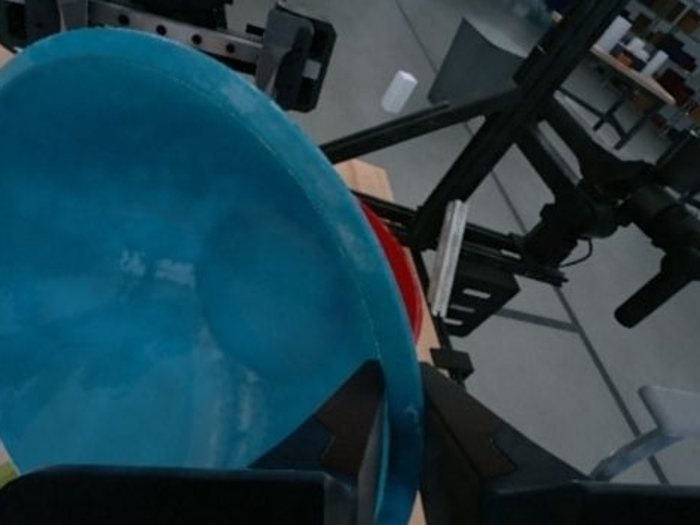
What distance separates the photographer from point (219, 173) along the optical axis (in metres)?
0.159

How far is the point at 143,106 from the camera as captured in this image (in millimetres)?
130

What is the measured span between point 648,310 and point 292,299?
0.608 m

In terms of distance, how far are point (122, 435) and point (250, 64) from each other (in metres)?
0.242

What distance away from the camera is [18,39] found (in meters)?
0.273

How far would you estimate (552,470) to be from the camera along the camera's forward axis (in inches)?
2.48

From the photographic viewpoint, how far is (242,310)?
7.14 inches

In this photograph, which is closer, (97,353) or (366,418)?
(366,418)

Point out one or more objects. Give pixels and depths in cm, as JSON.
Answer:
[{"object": "chair", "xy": [672, 426], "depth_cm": 83.3}]

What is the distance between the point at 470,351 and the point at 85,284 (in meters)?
1.934

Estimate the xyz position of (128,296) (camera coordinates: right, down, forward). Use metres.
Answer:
(-0.084, 0.013, 0.184)

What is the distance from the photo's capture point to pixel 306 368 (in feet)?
0.573

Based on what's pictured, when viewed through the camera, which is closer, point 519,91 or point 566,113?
point 519,91

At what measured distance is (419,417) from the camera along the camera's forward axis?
8.9 centimetres

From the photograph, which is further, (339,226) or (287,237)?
(287,237)

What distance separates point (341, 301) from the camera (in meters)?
0.161

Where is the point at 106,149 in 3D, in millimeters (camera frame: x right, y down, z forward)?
(-75, -35, 149)

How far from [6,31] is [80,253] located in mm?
186
